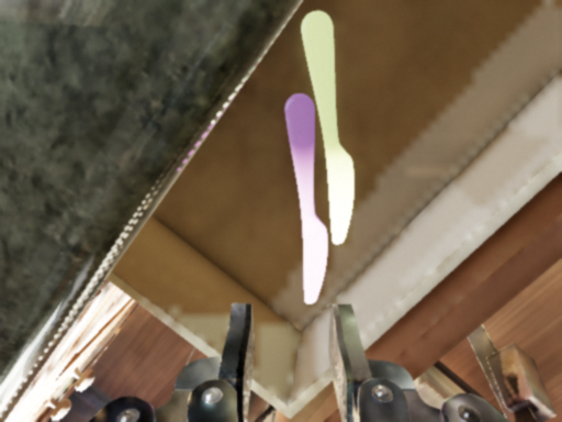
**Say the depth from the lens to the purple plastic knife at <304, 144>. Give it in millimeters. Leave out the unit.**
306

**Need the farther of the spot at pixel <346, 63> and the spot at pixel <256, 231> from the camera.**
spot at pixel <256, 231>

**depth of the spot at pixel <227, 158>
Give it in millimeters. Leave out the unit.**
326

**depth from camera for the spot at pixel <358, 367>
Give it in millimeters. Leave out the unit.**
113

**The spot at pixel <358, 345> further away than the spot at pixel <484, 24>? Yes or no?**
no

